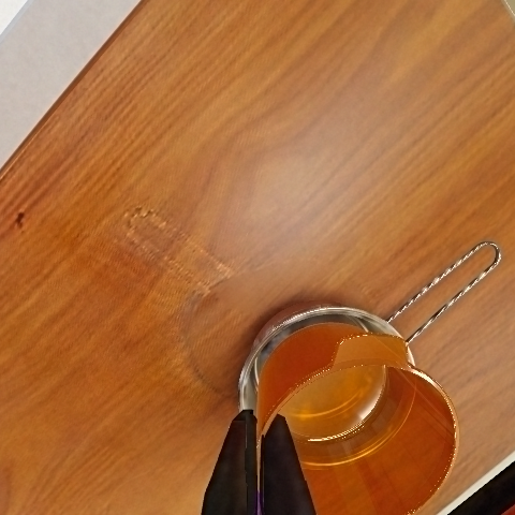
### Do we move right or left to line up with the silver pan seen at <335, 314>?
right

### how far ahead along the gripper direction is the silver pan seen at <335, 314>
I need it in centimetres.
4.8

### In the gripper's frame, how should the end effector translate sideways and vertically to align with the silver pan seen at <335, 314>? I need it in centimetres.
right 4.8; up 3.3

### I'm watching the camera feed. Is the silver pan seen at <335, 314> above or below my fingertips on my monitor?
above

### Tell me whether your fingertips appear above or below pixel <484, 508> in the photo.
above

